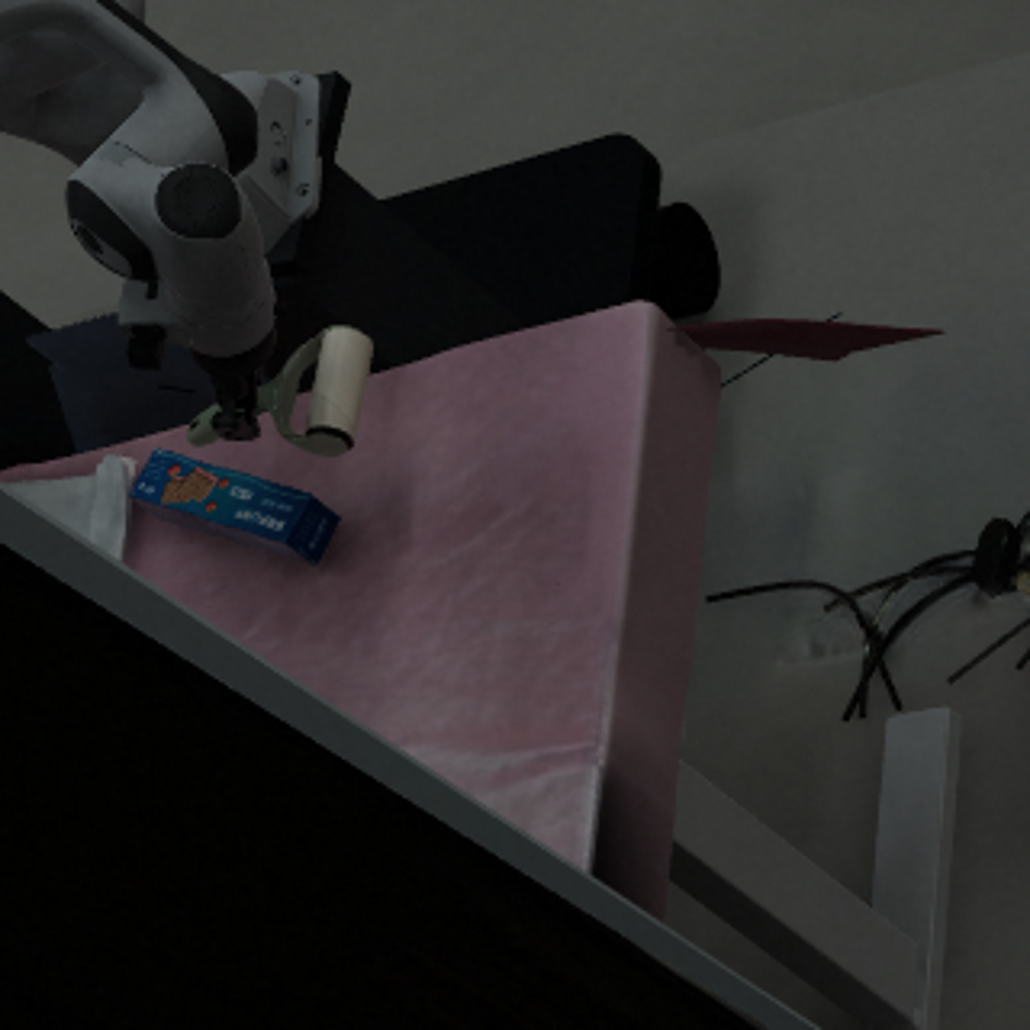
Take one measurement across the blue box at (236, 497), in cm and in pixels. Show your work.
Physical size ~ 6.2 cm
Opposite edges: (225, 538), (244, 473)
Apparent size = sqrt((244 - 225)**2 + (538 - 473)**2) = 68 px
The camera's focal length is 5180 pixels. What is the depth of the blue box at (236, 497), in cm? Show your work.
Distance from the camera = focal length * physical size / apparent size = 5180 * 6.2 / 68 = 472.3 cm
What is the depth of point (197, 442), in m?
4.528
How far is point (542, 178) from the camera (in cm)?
544.7
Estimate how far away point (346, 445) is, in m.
4.407
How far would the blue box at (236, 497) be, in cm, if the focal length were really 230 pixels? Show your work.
Distance from the camera = focal length * physical size / apparent size = 230 * 6.2 / 68 = 21.0 cm
